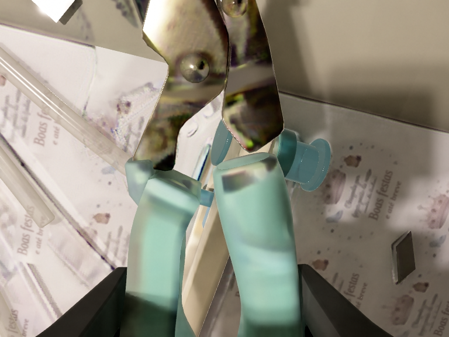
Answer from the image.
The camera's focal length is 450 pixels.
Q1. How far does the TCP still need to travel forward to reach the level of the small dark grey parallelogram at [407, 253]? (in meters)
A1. 0.067

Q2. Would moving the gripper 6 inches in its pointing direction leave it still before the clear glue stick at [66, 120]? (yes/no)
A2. No

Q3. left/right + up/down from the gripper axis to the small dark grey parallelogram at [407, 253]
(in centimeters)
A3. right 8.4 / down 4.5

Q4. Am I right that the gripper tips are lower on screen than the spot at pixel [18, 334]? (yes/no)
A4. No

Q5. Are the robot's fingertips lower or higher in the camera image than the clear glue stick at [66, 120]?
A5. Lower

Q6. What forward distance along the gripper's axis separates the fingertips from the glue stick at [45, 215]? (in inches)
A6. 2.5

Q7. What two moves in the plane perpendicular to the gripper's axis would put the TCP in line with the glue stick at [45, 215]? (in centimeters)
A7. left 6.7 / down 2.0

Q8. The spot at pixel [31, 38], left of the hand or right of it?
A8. left

